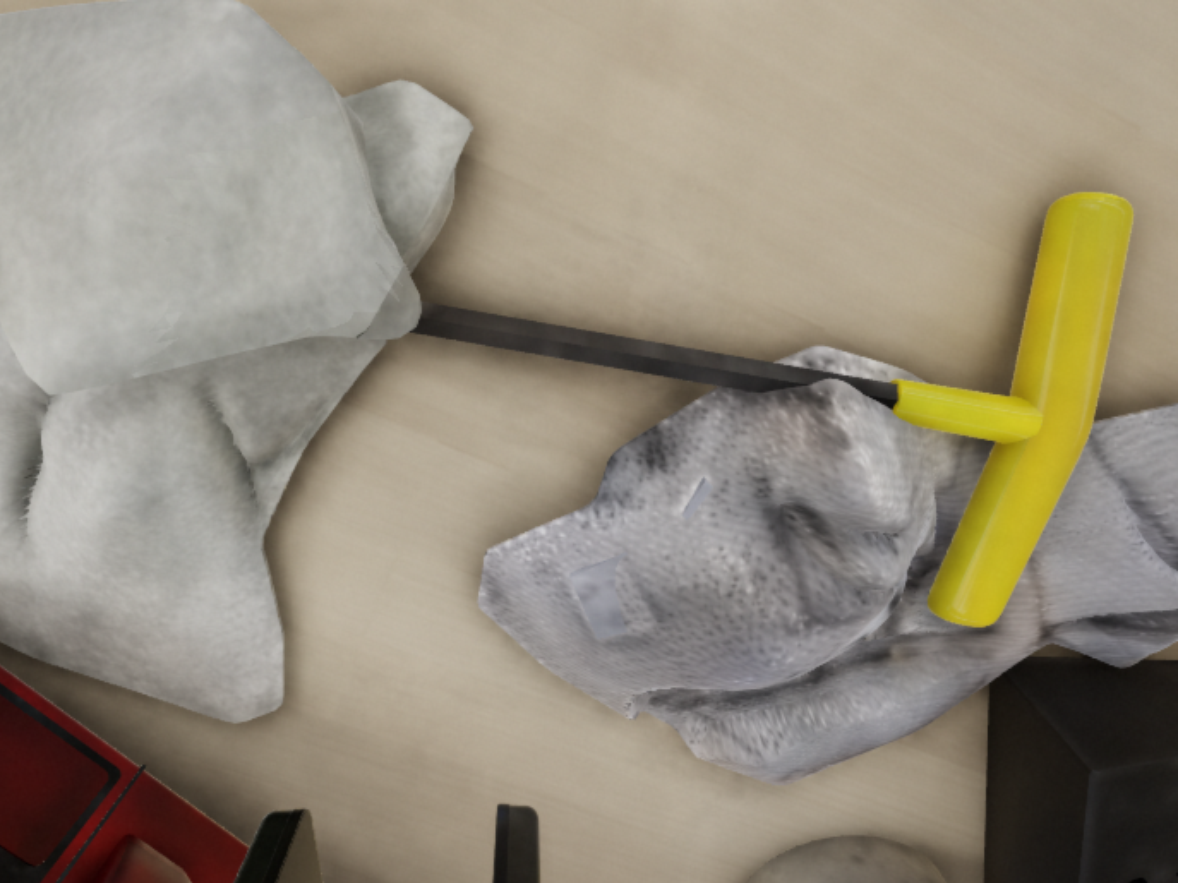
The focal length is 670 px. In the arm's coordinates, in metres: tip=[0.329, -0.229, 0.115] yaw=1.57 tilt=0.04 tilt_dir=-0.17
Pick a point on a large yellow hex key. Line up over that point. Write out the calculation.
Large yellow hex key: at (1048, 414)
Spot straight below the gripper: (472, 505)
Error right in the image ≈ 0.175 m
Error up in the image ≈ 0.040 m
Image right, in the arm's axes = (cos(yaw), sin(yaw)) = (cos(1.57), sin(1.57)) = (0.001, 1.000)
Image up, in the arm's axes = (-sin(yaw), cos(yaw)) = (-1.000, 0.001)
Move = error right × image right + error up × image up = 0.175 × (0.001, 1.000) + 0.040 × (-1.000, 0.001) = (-0.040, 0.175) m
Goal = tip + move = (0.329, -0.229) + (-0.040, 0.175) = (0.289, -0.054) m
Length of the move = √((-0.040)² + 0.175²) = 0.180 m
Lined up already (within 0.02 m)? 0.180 ≥ 0.02, so no
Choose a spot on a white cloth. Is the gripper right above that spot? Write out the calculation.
White cloth: at (24, 475)
Spot straight below the gripper: (472, 505)
Error right in the image ≈ -0.144 m
Error up in the image ≈ 0.017 m
Image right, in the arm's axes = (cos(yaw), sin(yaw)) = (cos(1.57), sin(1.57)) = (0.001, 1.000)
Image up, in the arm's axes = (-sin(yaw), cos(yaw)) = (-1.000, 0.001)
Move = error right × image right + error up × image up = -0.144 × (0.001, 1.000) + 0.017 × (-1.000, 0.001) = (-0.017, -0.144) m
Goal = tip + move = (0.329, -0.229) + (-0.017, -0.144) = (0.312, -0.373) m
Length of the move = √((-0.017)² + (-0.144)²) = 0.145 m
Lined up (within 0.02 m)? 0.145 ≥ 0.02, so no
